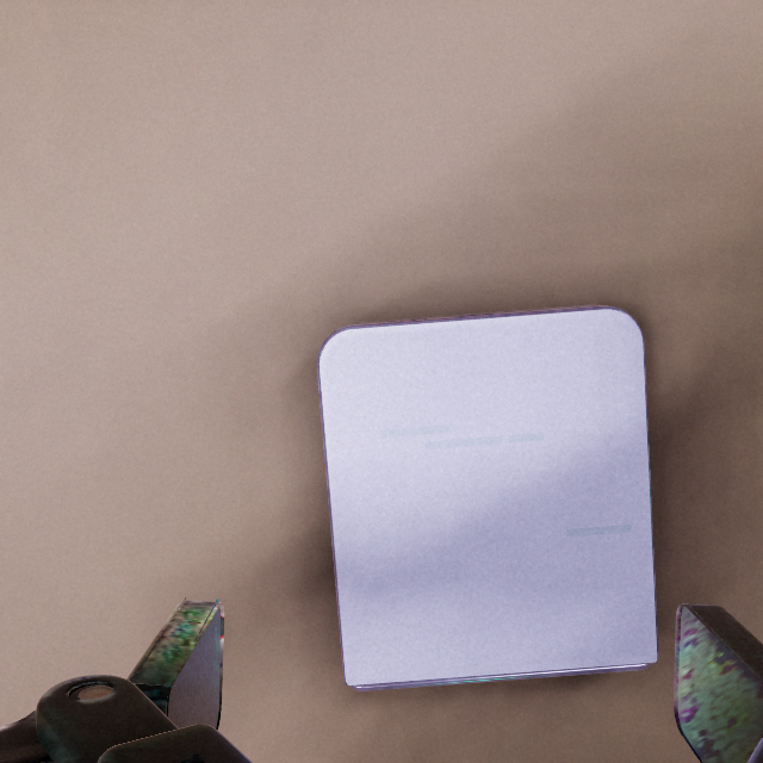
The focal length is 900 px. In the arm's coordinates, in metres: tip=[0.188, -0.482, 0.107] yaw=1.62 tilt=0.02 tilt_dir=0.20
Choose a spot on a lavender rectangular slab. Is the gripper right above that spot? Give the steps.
Lavender rectangular slab: at (470, 435)
Going straight down, the gripper lands at: (436, 564)
Offset right in the image ≈ 0.008 m
Offset up in the image ≈ 0.031 m
Image right, in the arm's axes = (cos(yaw), sin(yaw)) = (cos(1.62), sin(1.62)) = (-0.049, 0.999)
Image up, in the arm's axes = (-sin(yaw), cos(yaw)) = (-0.999, -0.049)
Move = offset right × image right + offset up × image up = 0.008 × (-0.049, 0.999) + 0.031 × (-0.999, -0.049) = (-0.031, 0.006) m
Target = tip + move = (0.188, -0.482) + (-0.031, 0.006) = (0.157, -0.476) m
Length of the move = √((-0.031)² + 0.006²) = 0.032 m
Lined up (within 0.02 m)? 0.032 ≥ 0.02, so no
